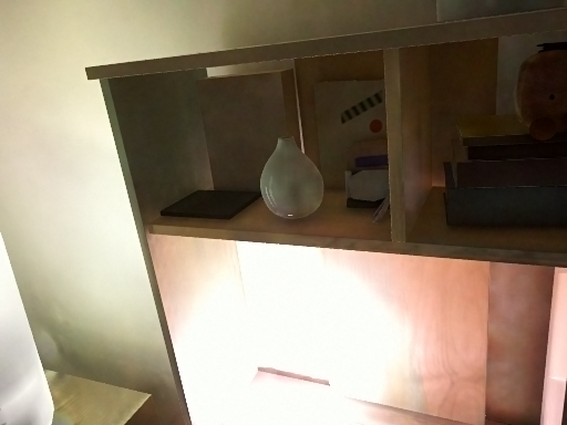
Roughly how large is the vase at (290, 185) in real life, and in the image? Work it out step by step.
Physical size ≈ 9.9 cm
Edges: (270, 158), (312, 213)
Apparent size = sqrt((312 - 270)^2 + (213 - 158)^2) = 69 px
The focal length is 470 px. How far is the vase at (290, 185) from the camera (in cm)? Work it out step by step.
Depth = focal length * physical size / apparent size = 470 * 9.9 / 69 = 67.4 cm
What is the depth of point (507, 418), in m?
0.911
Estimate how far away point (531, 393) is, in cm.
87.0
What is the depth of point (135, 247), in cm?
117.2
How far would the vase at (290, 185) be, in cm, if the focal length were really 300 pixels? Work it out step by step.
Depth = focal length * physical size / apparent size = 300 * 9.9 / 69 = 43.0 cm
